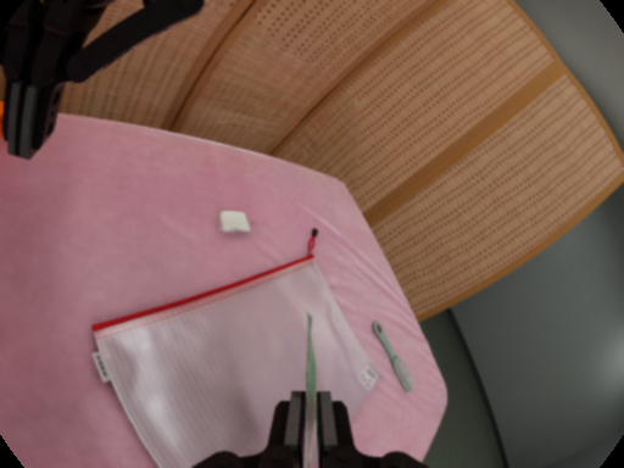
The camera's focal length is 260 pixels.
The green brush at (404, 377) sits 0.42 m from the camera.
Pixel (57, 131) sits 0.20 m from the camera.
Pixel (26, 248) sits 0.13 m from the camera.
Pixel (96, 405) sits 0.12 m from the camera.
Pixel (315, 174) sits 0.63 m from the camera.
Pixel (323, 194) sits 0.61 m from the camera.
